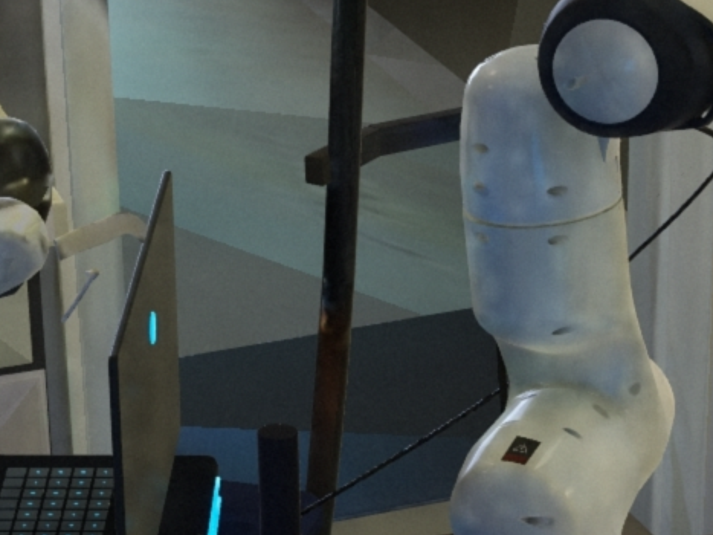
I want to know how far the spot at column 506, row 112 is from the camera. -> around 179 cm
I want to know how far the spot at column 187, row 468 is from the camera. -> around 225 cm
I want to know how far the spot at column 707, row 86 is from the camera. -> around 170 cm
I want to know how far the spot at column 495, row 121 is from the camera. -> around 180 cm
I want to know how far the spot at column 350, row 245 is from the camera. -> around 221 cm
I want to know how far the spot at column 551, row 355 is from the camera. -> around 190 cm
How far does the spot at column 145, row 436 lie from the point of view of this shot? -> around 200 cm
